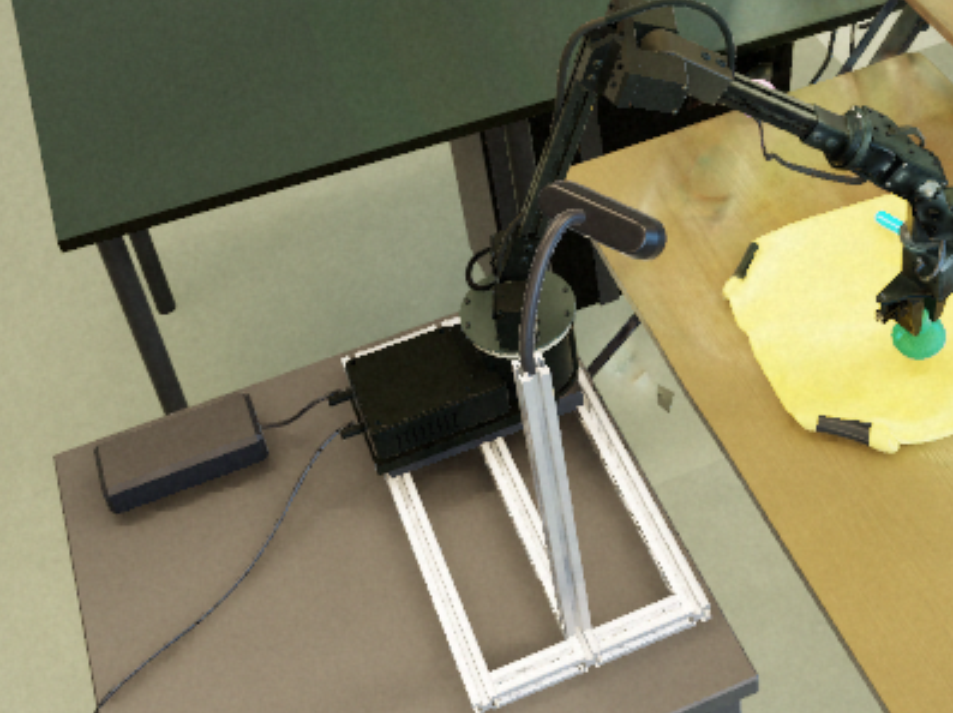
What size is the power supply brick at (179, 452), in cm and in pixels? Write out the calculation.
True size ≈ 13.8 cm
Edge pixels: (101, 481), (258, 425)
Apparent size = √((258 - 101)² + (481 - 425)²) = 167 px
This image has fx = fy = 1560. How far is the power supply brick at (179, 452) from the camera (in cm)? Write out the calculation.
Depth = focal length · true size / apparent size = 1560 · 13.8 / 167 = 128.9 cm
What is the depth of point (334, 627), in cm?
123.3
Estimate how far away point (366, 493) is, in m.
1.333
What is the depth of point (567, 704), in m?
1.162
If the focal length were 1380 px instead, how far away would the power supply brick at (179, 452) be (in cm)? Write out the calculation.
Depth = focal length · true size / apparent size = 1380 · 13.8 / 167 = 114.0 cm
